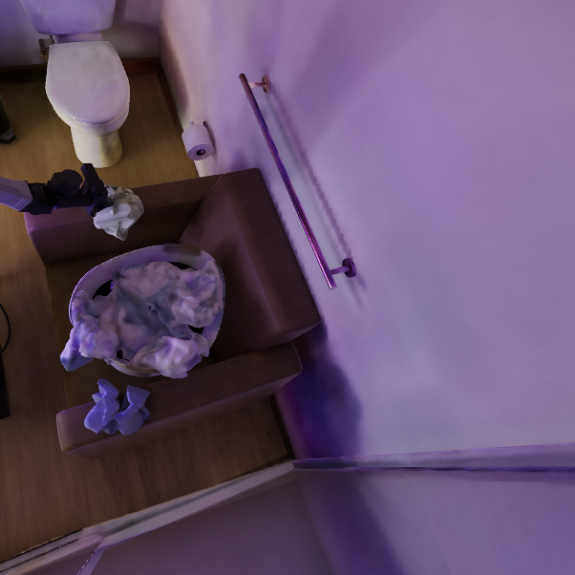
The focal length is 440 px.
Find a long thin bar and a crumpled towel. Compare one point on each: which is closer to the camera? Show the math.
Long thin bar: at (347, 264), depth ≈ 107.4 cm
Crumpled towel: at (161, 342), depth ≈ 118.4 cm
Depths: 107.4 < 118.4
Closer to the camera: long thin bar
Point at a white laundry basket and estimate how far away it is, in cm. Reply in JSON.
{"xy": [169, 251], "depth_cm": 136.5}
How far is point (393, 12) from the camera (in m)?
0.765
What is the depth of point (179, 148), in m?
2.504
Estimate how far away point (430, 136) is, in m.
0.748
